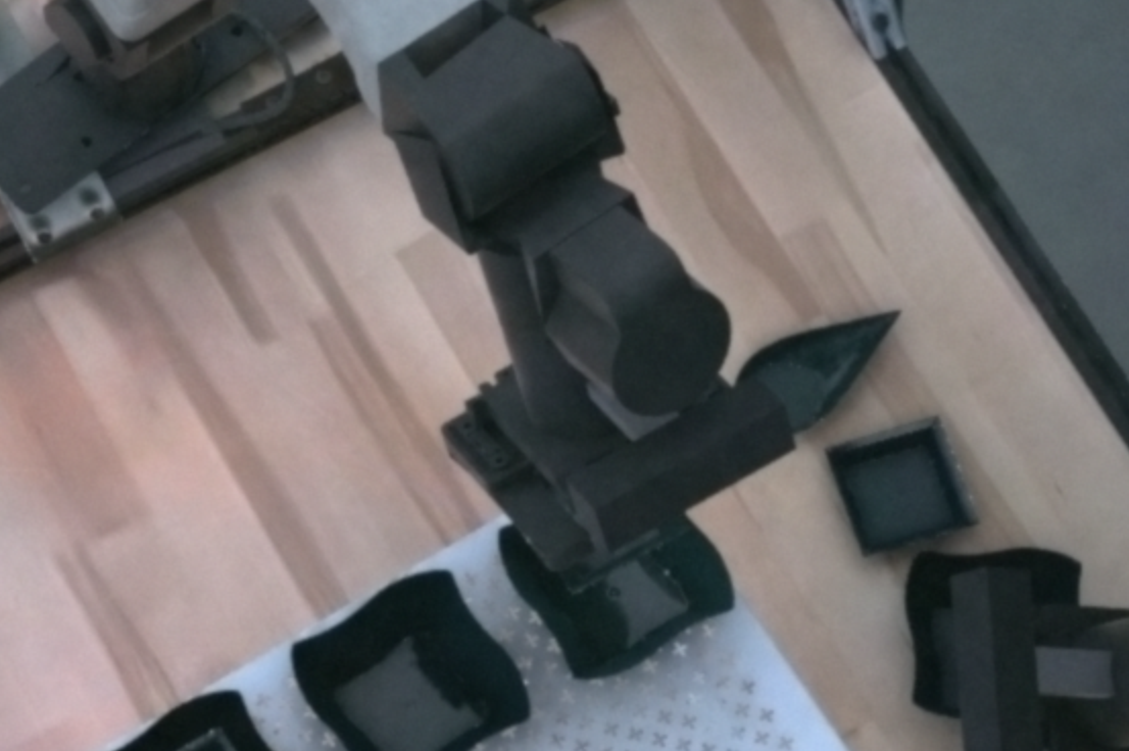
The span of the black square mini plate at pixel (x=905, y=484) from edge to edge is 0.2 feet.
